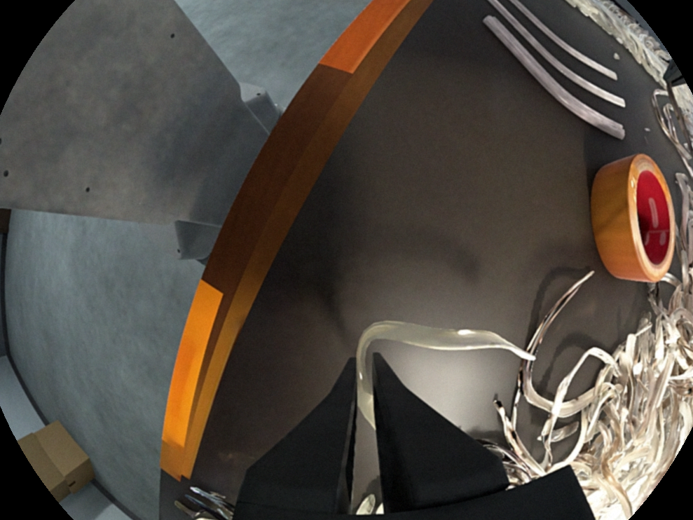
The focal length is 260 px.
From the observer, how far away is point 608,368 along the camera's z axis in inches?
5.23

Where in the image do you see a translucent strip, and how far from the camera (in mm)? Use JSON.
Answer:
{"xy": [394, 332], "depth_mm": 102}

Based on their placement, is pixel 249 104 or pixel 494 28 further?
pixel 249 104

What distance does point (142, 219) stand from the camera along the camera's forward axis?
20.2 centimetres

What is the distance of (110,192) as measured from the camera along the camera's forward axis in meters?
0.149

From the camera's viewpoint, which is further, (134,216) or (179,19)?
(134,216)

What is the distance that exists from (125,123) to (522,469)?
0.401 metres

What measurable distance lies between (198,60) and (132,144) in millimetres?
94

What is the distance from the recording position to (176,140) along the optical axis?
19.6cm

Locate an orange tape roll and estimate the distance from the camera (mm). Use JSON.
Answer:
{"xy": [629, 248], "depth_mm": 104}

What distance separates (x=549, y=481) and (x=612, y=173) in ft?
0.699

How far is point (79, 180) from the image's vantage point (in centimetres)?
11.4

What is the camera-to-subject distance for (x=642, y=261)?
0.323 feet

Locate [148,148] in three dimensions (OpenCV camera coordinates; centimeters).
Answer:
(-17.4, -9.7, 16.8)

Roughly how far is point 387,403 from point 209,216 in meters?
0.339

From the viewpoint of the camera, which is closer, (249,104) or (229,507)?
(229,507)

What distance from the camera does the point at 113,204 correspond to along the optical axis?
15.8cm

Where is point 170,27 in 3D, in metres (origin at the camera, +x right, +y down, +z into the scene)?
(-0.136, -0.177, 0.110)

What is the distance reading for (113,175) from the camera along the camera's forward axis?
0.145 metres
